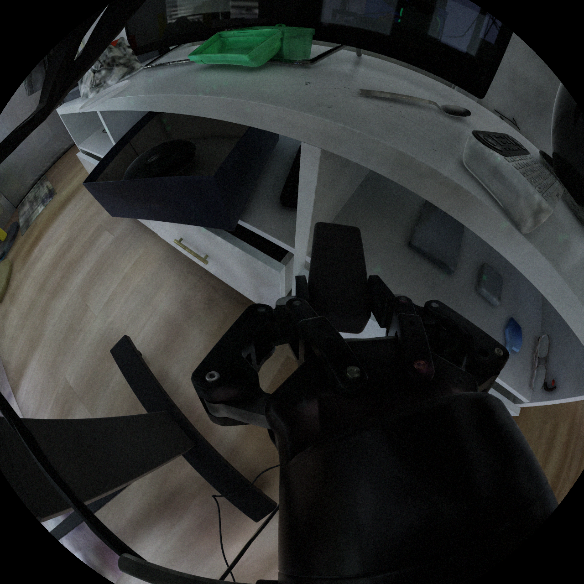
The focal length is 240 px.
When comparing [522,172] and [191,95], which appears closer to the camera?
[522,172]

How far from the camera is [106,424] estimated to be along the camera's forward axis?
0.257 m

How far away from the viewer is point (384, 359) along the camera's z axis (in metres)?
0.085

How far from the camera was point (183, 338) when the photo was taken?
2.241 ft

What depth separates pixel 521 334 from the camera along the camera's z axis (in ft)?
0.953

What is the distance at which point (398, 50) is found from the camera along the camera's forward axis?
0.190m

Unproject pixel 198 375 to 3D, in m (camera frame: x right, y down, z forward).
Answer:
(-0.033, 0.030, 0.075)

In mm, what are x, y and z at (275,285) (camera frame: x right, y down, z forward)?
(-30, -11, 416)

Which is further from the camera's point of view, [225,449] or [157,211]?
[225,449]

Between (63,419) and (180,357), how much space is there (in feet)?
1.597

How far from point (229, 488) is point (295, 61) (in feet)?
2.798

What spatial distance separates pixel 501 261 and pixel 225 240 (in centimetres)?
56.5

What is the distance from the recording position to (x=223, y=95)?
172mm

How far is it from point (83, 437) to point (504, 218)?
20.48 inches

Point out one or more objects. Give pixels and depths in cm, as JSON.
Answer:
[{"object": "green container", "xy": [254, 40], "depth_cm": 20.6}]

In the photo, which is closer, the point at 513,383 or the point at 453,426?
the point at 453,426

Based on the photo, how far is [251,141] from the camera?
31.1 cm

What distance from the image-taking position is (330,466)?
37mm
